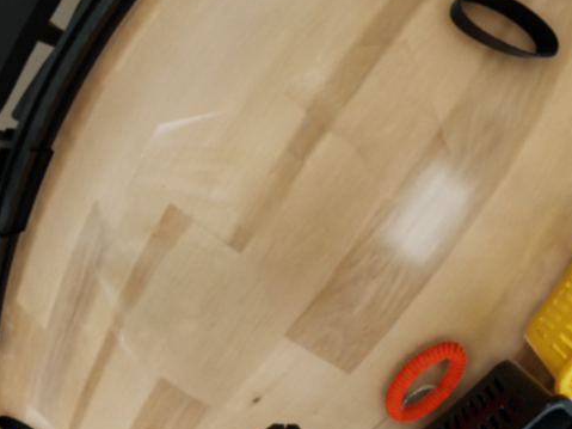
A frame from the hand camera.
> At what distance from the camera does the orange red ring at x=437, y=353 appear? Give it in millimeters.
About 170 mm.
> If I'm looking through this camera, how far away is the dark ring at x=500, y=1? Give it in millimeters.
136 mm or so.
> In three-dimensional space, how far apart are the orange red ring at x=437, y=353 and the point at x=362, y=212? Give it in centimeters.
Best guess: 9.0 cm.
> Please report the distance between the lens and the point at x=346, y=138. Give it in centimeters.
Roughly 16.6 cm.
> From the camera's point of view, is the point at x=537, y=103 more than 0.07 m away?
Yep
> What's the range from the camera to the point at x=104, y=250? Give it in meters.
The point at x=104, y=250 sits about 0.186 m away.
